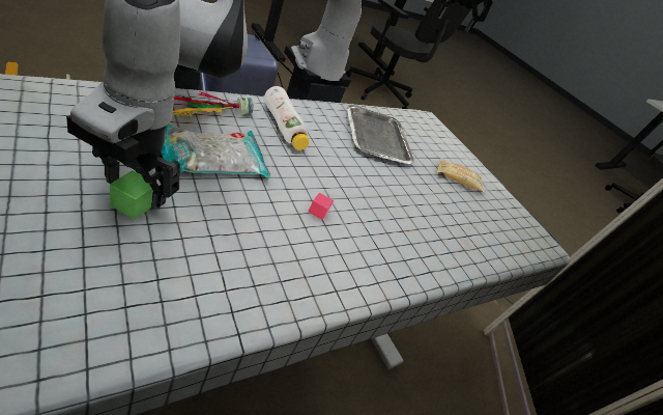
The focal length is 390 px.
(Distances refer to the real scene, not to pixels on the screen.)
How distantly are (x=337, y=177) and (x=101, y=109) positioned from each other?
21.74 inches

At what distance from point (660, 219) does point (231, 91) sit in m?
1.363

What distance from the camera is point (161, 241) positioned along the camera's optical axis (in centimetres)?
64.3

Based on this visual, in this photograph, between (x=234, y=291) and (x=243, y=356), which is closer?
(x=243, y=356)

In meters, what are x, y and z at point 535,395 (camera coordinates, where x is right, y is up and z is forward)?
(0.719, -0.664, 1.370)

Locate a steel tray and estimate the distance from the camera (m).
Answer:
(377, 135), 1.172 m

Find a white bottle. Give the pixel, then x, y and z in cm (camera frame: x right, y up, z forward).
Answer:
[275,94], at (-14.8, 29.5, 101.7)

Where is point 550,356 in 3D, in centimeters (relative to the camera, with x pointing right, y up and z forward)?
(77.4, -52.5, 137.0)

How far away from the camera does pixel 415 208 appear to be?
0.975 meters

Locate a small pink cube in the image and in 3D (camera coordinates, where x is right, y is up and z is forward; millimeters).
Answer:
(320, 202), at (-22, 10, 800)

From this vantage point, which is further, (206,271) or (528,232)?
(528,232)

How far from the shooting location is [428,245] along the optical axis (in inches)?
34.85

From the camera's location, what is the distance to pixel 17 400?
43.0cm

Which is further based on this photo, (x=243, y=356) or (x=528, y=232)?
(x=528, y=232)

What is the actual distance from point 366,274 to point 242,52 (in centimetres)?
44.7

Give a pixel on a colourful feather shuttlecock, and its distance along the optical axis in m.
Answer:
(243, 108), 0.975 m

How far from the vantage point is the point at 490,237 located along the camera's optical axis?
100.1cm

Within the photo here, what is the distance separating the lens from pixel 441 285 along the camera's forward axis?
80.5 centimetres

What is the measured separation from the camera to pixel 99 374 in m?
0.476

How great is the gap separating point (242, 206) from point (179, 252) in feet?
0.541

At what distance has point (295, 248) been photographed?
2.415 feet
